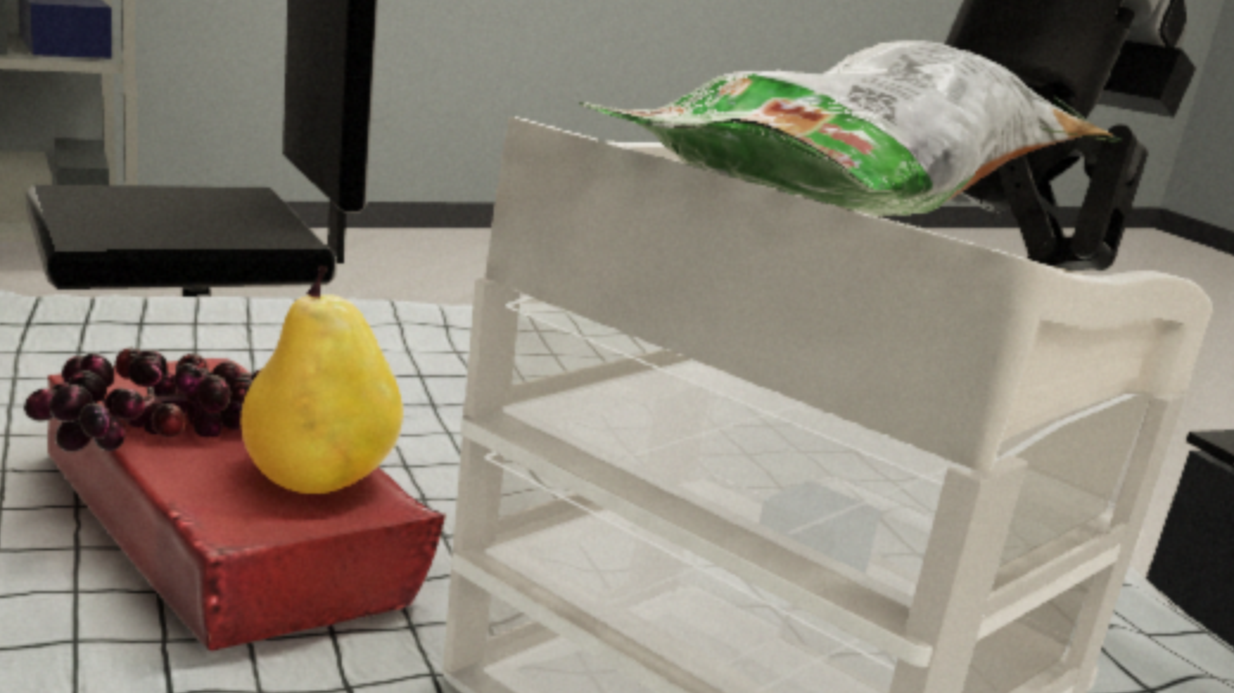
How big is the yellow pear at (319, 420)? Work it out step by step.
Actual size: about 8.6 cm
Edge pixels: (286, 488), (368, 325)
Size in the image = sqrt((368 - 286)^2 + (488 - 325)^2) = 182 px
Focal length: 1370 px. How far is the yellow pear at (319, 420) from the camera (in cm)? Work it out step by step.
Depth = focal length * actual size / size in the image = 1370 * 8.6 / 182 = 64.7 cm
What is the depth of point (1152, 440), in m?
0.48
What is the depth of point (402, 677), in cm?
60.3
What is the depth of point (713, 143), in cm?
44.0
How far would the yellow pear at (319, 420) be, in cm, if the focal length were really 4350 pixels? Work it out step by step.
Depth = focal length * actual size / size in the image = 4350 * 8.6 / 182 = 205.5 cm
